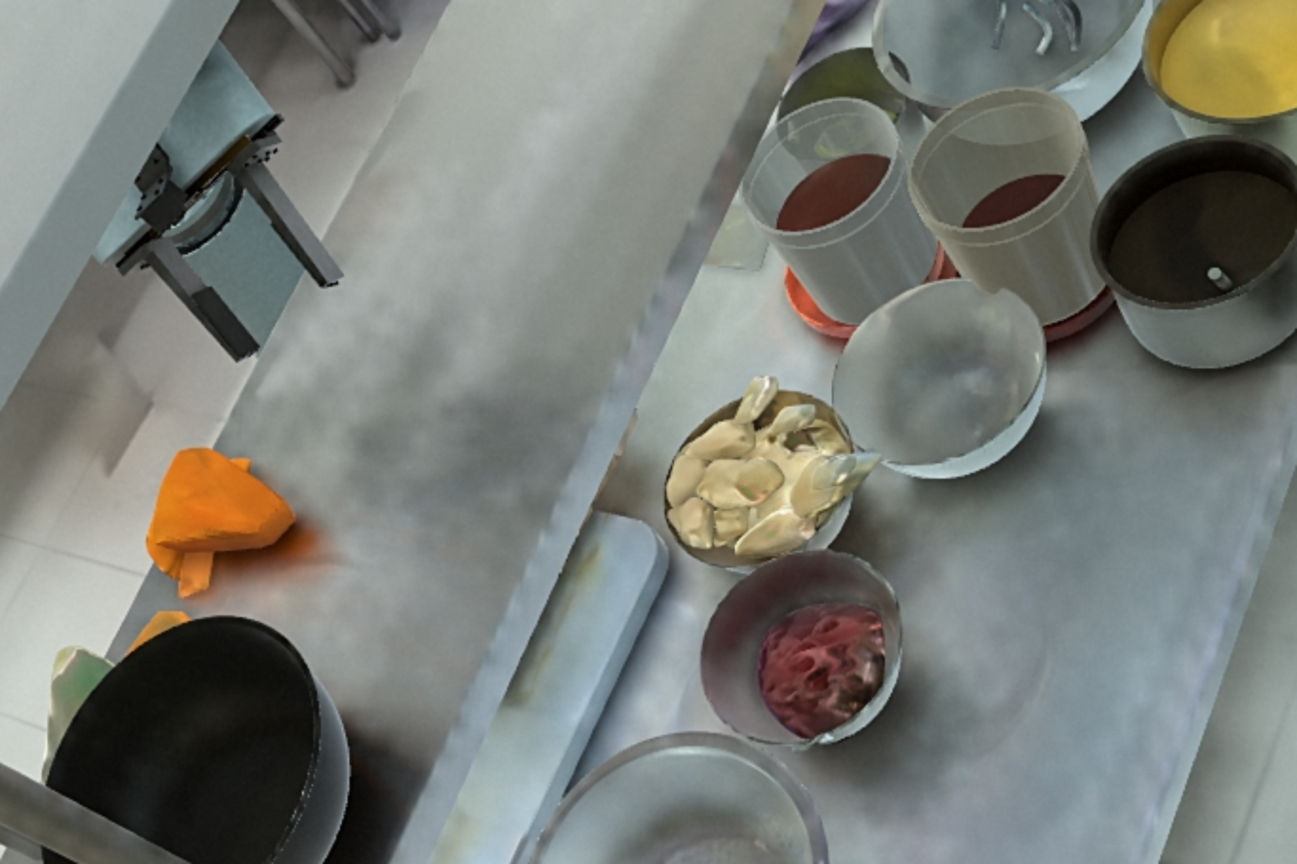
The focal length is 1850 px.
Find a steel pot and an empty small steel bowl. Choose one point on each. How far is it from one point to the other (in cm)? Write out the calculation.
Steel pot: at (1237, 204), depth ≈ 146.3 cm
Empty small steel bowl: at (931, 380), depth ≈ 159.8 cm
Offset across the image ≈ 24.8 cm
Depth offset = 159.8 - 146.3 = 13.5 cm
Straight-line distance = √(offset across the image² + depth offset²) = √(24.8² + 13.5²) = 28.2 cm
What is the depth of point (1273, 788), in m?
2.154
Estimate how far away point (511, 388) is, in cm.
116.8
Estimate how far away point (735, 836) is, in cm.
145.9
